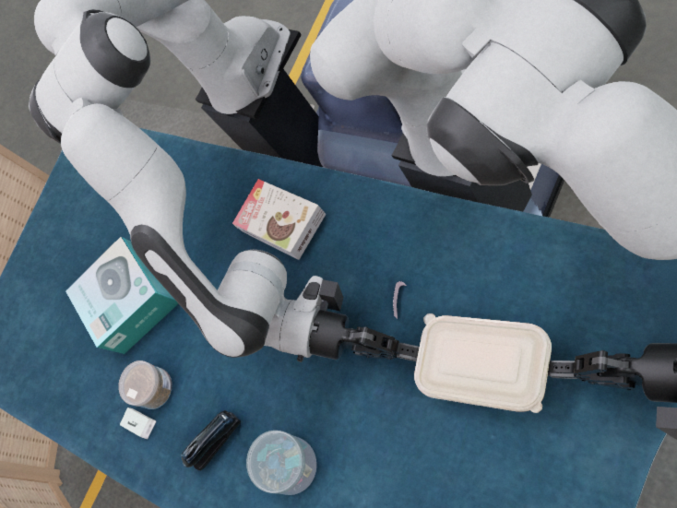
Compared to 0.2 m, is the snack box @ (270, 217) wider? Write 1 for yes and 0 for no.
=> 0
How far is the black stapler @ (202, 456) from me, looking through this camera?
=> Approx. 1.26 m.
